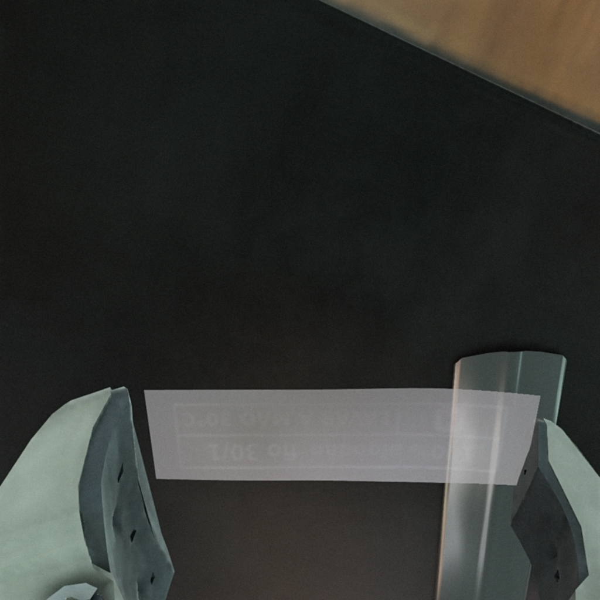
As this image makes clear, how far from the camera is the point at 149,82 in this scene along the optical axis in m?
0.143

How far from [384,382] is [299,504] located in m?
0.063

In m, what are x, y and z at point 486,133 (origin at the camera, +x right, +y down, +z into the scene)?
(0.055, -0.050, 0.147)

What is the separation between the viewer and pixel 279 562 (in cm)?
20.7

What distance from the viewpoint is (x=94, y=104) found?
0.475 feet

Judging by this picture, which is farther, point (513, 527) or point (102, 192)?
point (102, 192)

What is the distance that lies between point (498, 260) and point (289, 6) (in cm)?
9.9

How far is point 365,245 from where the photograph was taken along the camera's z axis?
0.159 m

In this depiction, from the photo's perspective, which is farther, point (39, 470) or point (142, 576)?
point (142, 576)

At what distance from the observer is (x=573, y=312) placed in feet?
0.546

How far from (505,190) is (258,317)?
8.9 cm

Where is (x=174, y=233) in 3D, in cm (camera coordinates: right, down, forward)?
(-4.0, -2.1, 15.8)

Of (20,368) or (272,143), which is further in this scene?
(20,368)

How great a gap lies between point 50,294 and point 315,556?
14.7 cm

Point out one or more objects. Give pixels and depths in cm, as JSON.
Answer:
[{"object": "translucent label", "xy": [410, 437], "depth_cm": 10.9}]

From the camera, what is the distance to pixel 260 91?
143 millimetres

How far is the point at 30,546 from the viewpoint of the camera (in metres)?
0.065

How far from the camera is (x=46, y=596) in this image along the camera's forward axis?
6.6cm
